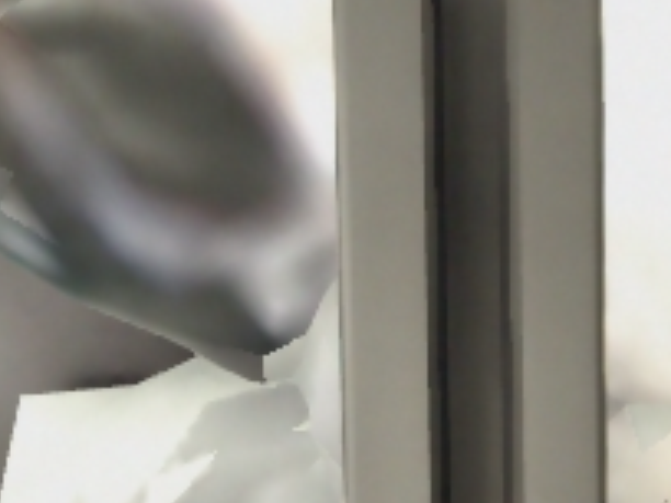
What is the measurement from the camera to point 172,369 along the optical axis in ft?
0.718

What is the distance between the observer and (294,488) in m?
0.199

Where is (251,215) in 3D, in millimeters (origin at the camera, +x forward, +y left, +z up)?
(187, 9, 4)

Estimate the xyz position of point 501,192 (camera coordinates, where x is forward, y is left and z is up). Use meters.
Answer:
(0.132, -0.013, 0.005)

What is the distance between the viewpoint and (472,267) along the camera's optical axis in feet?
0.434

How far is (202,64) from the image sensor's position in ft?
0.591

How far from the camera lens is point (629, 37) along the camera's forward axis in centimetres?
18.1

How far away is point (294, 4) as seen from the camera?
17.8 centimetres

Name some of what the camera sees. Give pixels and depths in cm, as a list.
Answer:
- rail [458, 110]: 13.2 cm

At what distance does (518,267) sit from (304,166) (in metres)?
0.061

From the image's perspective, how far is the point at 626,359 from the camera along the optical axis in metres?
0.177

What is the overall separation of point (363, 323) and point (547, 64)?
0.076 ft

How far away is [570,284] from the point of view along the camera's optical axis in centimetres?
12.6

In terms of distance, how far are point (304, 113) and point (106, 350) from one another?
0.058 m
